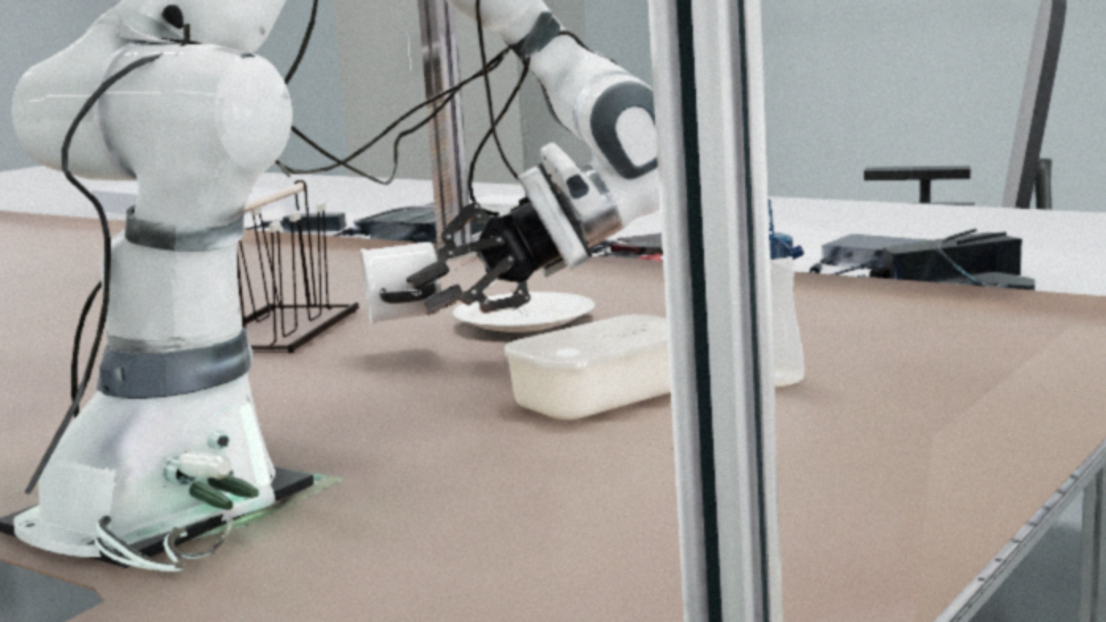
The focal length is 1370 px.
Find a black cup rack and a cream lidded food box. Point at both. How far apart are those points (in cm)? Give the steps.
Black cup rack: pixel (291, 333), depth ≈ 177.7 cm
Cream lidded food box: pixel (605, 382), depth ≈ 139.5 cm
Offset in the image plane ≈ 41.7 cm
Depth offset = 177.7 − 139.5 = 38.2 cm
Distance = √(offset in the image plane² + depth offset²) = √(41.7² + 38.2²) = 56.6 cm
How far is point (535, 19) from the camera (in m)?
1.577
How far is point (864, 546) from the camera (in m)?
1.054
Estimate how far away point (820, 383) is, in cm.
147.7
